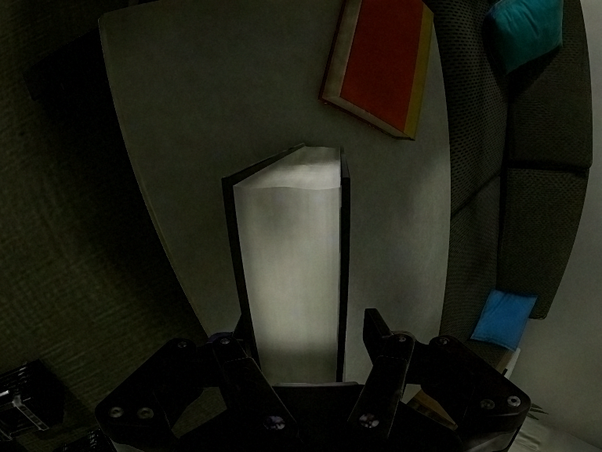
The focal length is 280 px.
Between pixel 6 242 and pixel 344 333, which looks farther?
pixel 6 242

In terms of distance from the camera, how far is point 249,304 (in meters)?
0.125

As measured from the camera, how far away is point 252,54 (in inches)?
10.42

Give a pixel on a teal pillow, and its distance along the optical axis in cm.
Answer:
(509,38), 49.7 cm

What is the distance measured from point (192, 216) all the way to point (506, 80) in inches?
41.86

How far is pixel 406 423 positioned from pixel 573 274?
1.606 m

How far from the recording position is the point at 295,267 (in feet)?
0.379

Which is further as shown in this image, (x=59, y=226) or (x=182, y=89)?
(x=59, y=226)

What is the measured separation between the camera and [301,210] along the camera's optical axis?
0.107 metres

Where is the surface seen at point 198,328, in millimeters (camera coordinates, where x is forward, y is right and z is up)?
(799, -315, -315)

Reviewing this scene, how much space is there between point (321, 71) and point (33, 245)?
739 millimetres

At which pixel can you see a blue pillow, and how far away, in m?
(513, 313), 0.999 m

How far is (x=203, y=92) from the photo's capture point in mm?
250

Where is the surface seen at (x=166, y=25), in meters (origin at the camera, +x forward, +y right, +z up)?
(0.206, -0.130, 0.194)

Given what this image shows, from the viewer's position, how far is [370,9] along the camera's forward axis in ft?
0.920

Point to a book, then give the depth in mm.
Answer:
(303, 229), 110 mm

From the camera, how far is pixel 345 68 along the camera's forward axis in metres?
0.295

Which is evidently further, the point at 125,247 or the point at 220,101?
the point at 125,247

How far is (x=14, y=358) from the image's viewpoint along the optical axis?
1.499 ft

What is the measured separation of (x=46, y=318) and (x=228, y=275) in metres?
0.661
